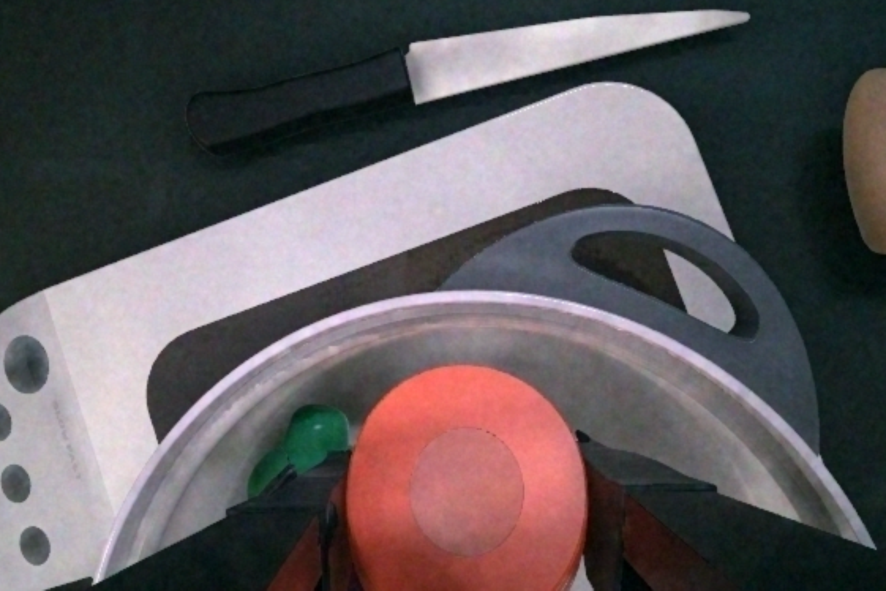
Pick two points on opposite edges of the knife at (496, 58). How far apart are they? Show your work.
Physical size ~ 12.8 cm
Endpoints: (188, 129), (714, 9)
Apparent size = sqrt((714 - 188)**2 + (129 - 9)**2) = 540 px
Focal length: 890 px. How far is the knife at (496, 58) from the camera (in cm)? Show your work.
Distance from the camera = focal length * physical size / apparent size = 890 * 12.8 / 540 = 21.1 cm
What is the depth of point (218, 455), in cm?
14.6
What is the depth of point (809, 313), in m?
0.208
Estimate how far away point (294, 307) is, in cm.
18.9
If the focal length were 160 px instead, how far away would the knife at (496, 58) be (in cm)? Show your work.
Distance from the camera = focal length * physical size / apparent size = 160 * 12.8 / 540 = 3.8 cm
